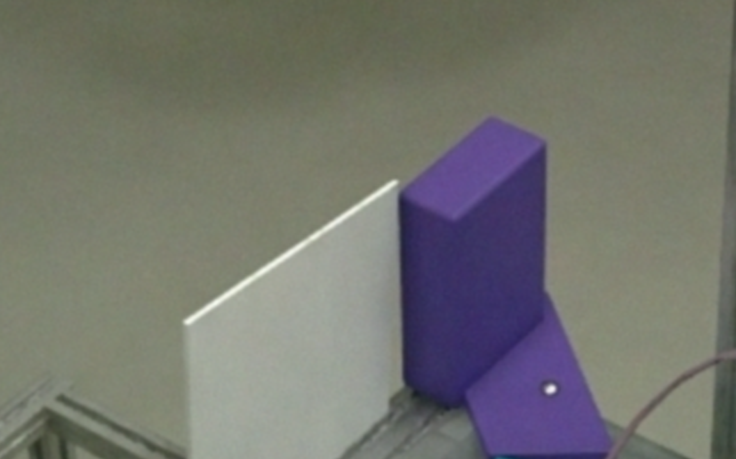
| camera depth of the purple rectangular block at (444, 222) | 2.4 m |
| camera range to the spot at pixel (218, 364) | 2.3 m |
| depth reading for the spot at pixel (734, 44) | 2.2 m |
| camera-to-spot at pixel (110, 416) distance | 2.5 m |
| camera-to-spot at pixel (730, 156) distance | 2.3 m |
